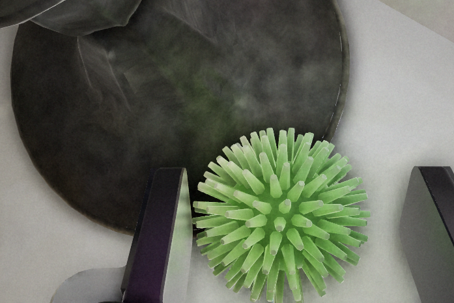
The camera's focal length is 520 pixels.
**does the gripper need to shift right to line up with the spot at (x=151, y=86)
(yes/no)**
no

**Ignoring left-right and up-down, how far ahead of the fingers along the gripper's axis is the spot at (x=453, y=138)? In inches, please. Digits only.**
0.8

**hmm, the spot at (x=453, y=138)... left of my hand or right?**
right

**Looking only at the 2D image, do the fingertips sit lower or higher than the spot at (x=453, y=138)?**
lower

